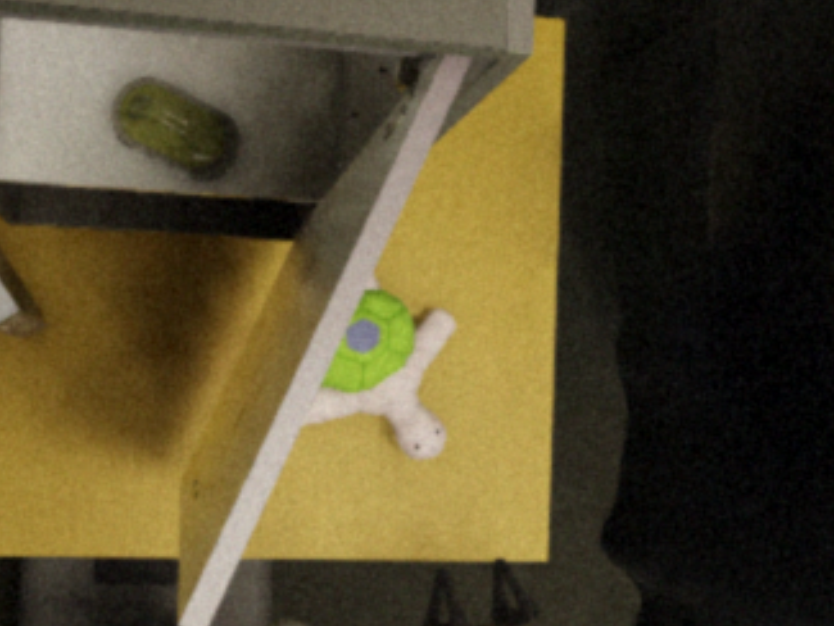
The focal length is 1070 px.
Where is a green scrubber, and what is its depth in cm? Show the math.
Pixel: (193, 137)
Edge pixels: (115, 98), (235, 159)
Size in the image = sqrt((235 - 115)^2 + (159 - 98)^2) = 135 px
True size ≈ 14.0 cm
Distance from the camera = focal length * true size / size in the image = 1070 * 14.0 / 135 = 111.0 cm
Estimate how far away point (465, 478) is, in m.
1.541
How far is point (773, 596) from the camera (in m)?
1.740
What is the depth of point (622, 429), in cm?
238.0
